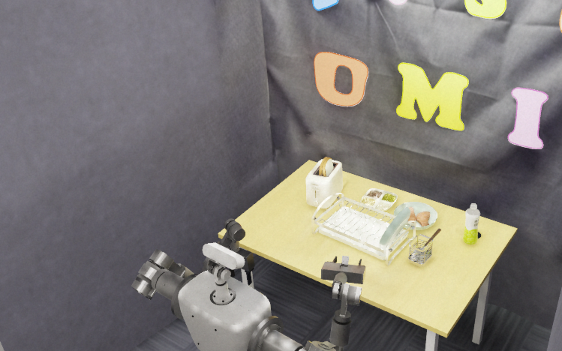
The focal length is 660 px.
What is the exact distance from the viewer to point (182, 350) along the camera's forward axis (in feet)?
11.707

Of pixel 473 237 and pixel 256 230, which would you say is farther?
pixel 256 230

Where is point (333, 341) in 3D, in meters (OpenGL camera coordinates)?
(0.195, -0.618, -2.440)

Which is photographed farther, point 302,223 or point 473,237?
point 302,223

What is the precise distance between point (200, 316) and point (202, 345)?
16.4 cm

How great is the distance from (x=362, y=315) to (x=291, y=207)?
0.831 m

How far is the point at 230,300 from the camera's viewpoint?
226.2 cm

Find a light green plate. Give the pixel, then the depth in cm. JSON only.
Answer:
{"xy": [398, 222], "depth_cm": 286.7}

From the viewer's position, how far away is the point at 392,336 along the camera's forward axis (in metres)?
3.565

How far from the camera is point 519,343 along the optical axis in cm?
346.9

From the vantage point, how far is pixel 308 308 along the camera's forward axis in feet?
12.396

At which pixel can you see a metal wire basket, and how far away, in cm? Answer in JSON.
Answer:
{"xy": [425, 256], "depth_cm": 295.5}

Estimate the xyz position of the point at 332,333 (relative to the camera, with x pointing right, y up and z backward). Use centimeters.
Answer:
(19.2, -58.7, -243.7)

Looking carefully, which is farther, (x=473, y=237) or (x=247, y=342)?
(x=473, y=237)

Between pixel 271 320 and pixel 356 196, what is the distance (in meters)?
1.315

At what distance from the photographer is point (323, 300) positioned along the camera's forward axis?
12.557 ft

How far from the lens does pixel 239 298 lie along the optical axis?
2262mm

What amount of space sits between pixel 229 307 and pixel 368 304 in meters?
1.711

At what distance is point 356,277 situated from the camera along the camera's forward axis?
253.0 centimetres
